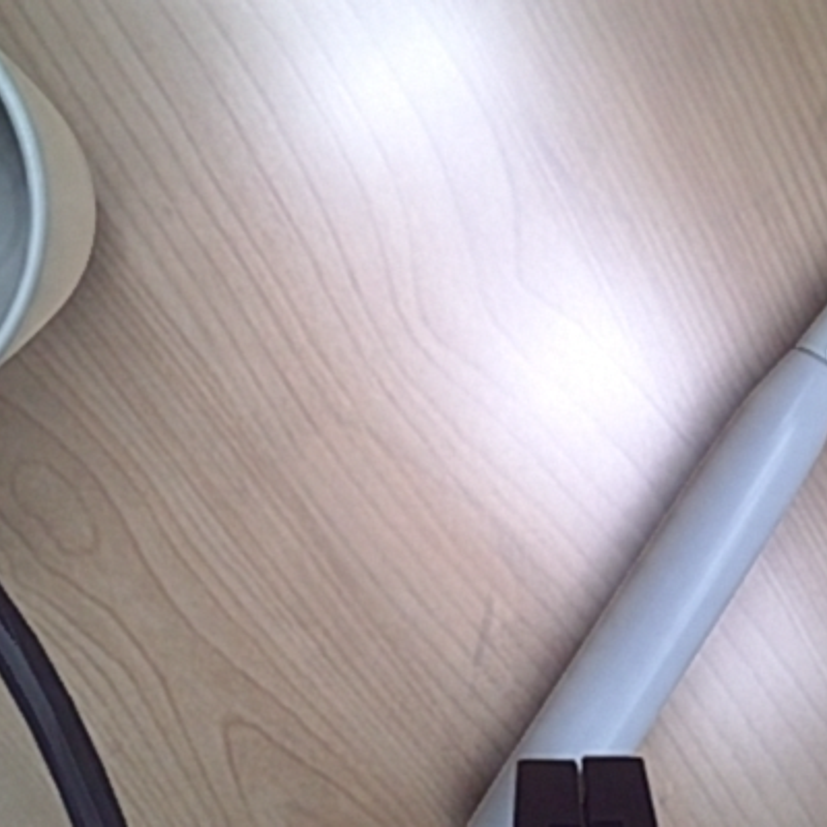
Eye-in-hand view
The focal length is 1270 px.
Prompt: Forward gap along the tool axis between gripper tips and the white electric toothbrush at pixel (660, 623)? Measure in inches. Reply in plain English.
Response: Projected onto the approach axis, the distance from the fingertips to the white electric toothbrush at pixel (660, 623) comes to 4.5 inches.

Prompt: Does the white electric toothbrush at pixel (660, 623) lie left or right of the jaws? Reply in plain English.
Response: The white electric toothbrush at pixel (660, 623) lies to the gripper's right.

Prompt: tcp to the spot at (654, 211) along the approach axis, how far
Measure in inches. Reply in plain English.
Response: Measured along the approach axis, the fingertips are short of the spot at (654, 211) by 5.9 inches.

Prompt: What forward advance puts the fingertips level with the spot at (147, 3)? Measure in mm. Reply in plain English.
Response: In the pointing direction, the distance still to close between the jaws and the spot at (147, 3) is 133 millimetres.

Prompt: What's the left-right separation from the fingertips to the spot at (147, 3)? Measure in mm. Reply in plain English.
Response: The left/right gap between the gripper fingers and the spot at (147, 3) measures 88 millimetres left.

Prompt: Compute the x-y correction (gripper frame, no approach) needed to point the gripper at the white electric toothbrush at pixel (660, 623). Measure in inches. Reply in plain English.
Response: In the tool frame, pointing the fingers straight at the white electric toothbrush at pixel (660, 623) calls for a shift of 1.0 inches right and 1.3 inches down.

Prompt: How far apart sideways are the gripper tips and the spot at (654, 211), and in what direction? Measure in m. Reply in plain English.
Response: Compared with the fingertips, the spot at (654, 211) sits off to the side by 0.024 metres right.

